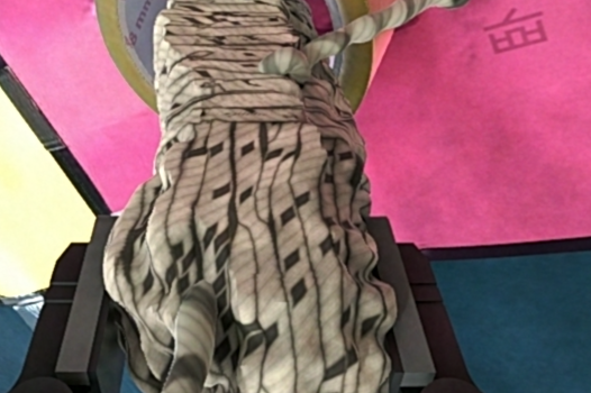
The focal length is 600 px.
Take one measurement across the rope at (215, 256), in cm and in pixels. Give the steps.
Actual size: about 5.2 cm
Opposite edges: (110, 235), (394, 293)
Apparent size = sqrt((394 - 110)^2 + (293 - 235)^2) = 290 px
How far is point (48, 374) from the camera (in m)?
0.100
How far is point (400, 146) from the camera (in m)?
0.261
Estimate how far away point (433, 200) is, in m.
0.271
